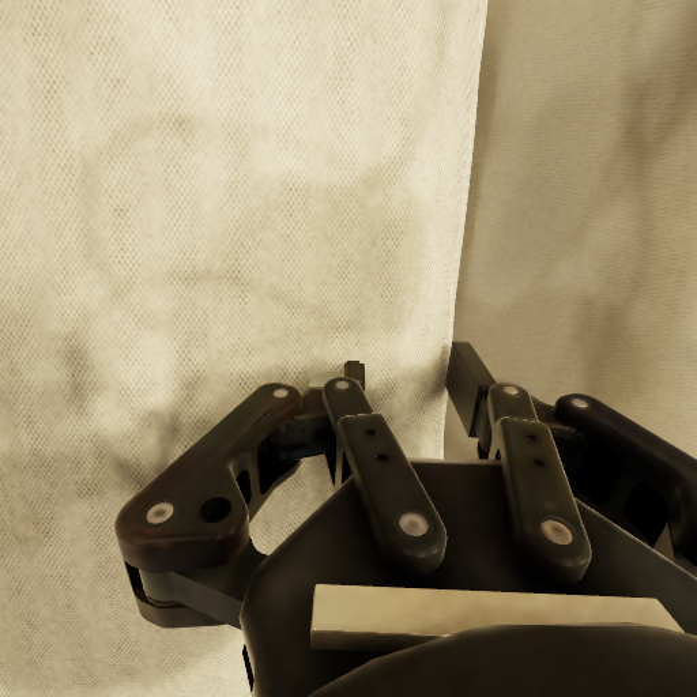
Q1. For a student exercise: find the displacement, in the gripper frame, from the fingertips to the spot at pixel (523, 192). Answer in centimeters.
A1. right 14.7 centimetres, up 5.0 centimetres, forward 26.7 centimetres

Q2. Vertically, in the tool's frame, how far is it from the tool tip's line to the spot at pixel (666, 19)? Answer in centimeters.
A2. up 16.9 centimetres

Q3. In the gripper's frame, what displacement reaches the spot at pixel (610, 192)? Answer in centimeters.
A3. right 18.9 centimetres, up 5.5 centimetres, forward 19.5 centimetres

